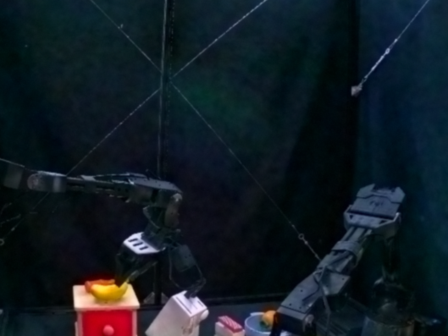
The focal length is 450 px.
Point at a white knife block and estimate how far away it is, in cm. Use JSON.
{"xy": [168, 327], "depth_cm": 100.9}
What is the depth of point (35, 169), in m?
1.113
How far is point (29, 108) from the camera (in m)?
1.076
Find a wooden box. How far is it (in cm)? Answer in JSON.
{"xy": [113, 328], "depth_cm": 99.9}
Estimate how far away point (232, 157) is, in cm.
125.4
